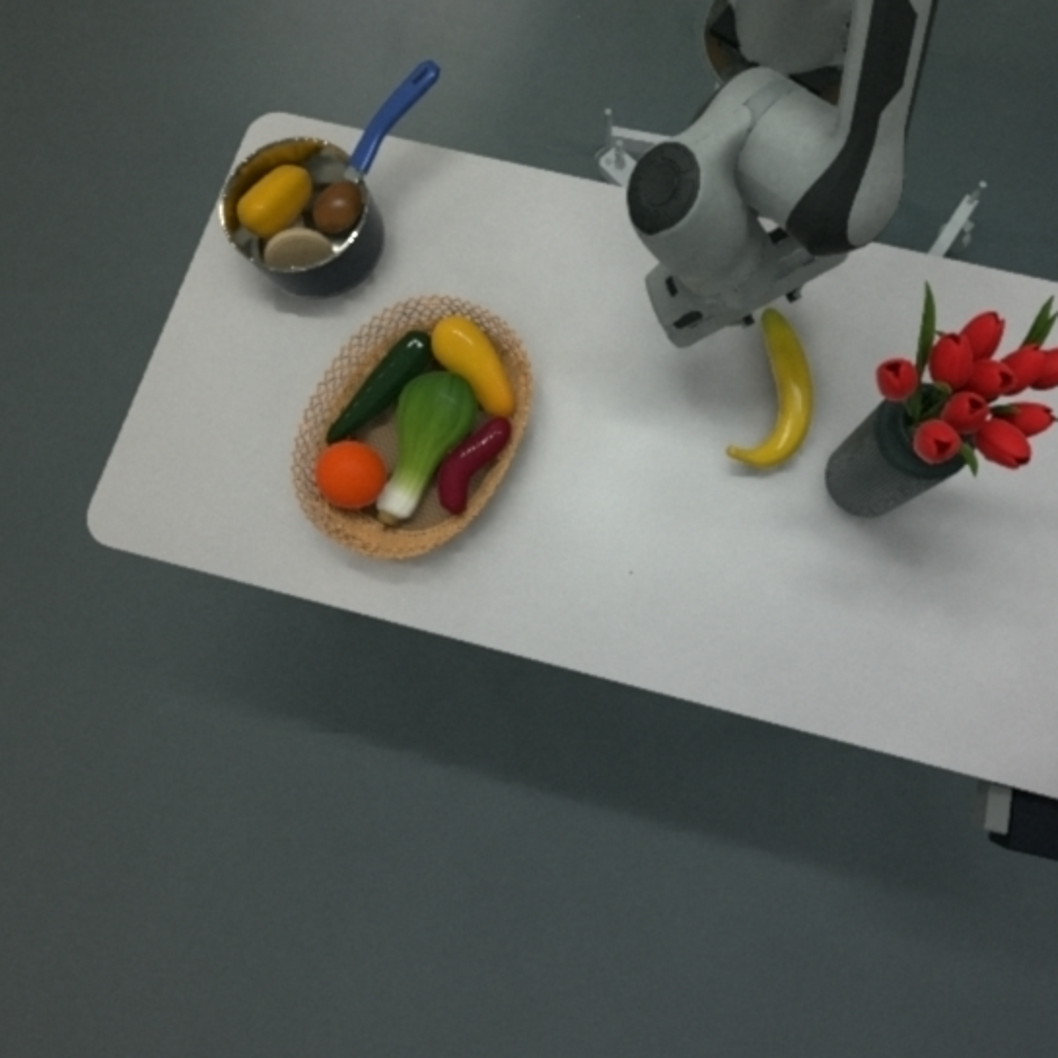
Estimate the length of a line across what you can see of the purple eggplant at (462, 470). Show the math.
Physical size: about 12.0 cm
Opposite edges: (440, 505), (499, 416)
Size in pixels = sqrt((499 - 440)^2 + (505 - 416)^2) = 107 px
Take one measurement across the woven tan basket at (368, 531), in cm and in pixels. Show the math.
Physical size: about 22.8 cm
Opposite edges: (324, 376), (501, 477)
Size in pixels = sqrt((501 - 324)^2 + (477 - 376)^2) = 204 px
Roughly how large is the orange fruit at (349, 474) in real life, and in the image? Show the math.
Physical size: about 7.3 cm
Opposite edges: (315, 474), (386, 474)
Size in pixels = 386 - 315 = 71 px
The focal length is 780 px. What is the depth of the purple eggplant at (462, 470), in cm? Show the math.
Depth = focal length * physical size / size in pixels = 780 * 12.0 / 107 = 87.5 cm
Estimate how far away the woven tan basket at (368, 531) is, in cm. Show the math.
Depth = focal length * physical size / size in pixels = 780 * 22.8 / 204 = 87.2 cm
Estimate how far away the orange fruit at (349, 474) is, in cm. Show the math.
Depth = focal length * physical size / size in pixels = 780 * 7.3 / 71 = 80.2 cm
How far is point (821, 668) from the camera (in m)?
0.850
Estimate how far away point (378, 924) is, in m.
1.497
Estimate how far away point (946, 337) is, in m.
0.605
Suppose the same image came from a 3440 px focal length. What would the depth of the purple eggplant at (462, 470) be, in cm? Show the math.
Depth = focal length * physical size / size in pixels = 3440 * 12.0 / 107 = 385.8 cm
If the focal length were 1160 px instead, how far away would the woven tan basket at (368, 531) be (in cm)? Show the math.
Depth = focal length * physical size / size in pixels = 1160 * 22.8 / 204 = 129.6 cm
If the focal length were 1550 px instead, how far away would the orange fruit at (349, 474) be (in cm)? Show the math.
Depth = focal length * physical size / size in pixels = 1550 * 7.3 / 71 = 159.4 cm
